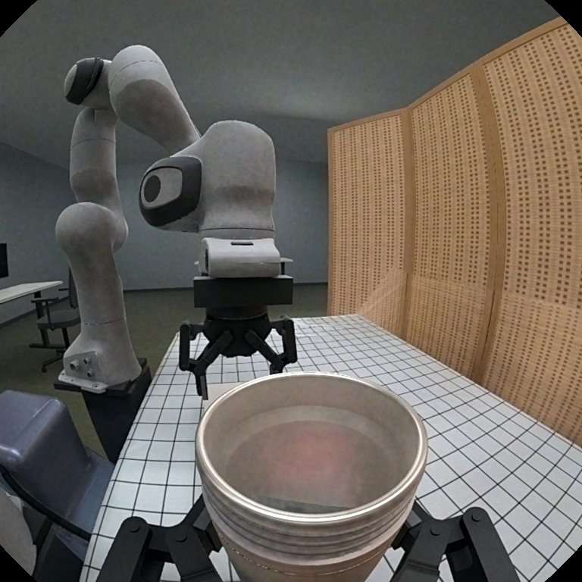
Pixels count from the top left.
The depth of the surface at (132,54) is 26.1 centimeters.
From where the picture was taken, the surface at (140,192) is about 27.1 centimeters away.
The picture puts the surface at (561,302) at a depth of 43.3 centimeters.
